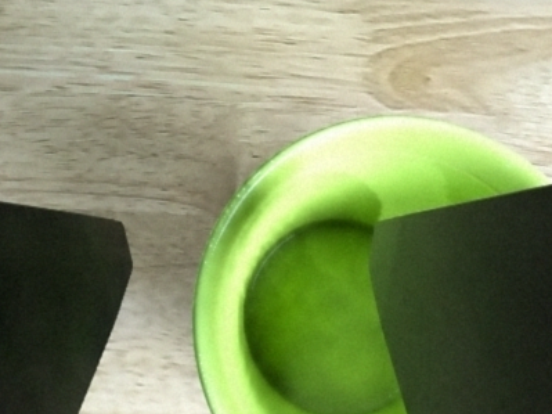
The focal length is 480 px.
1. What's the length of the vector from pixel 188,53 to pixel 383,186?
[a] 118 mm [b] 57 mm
a
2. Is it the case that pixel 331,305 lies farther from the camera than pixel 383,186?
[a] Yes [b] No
a
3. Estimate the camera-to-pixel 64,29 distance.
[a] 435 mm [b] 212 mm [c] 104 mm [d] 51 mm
b
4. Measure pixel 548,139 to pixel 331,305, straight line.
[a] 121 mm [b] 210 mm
a
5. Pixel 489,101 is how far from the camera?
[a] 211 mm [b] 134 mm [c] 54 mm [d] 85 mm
a
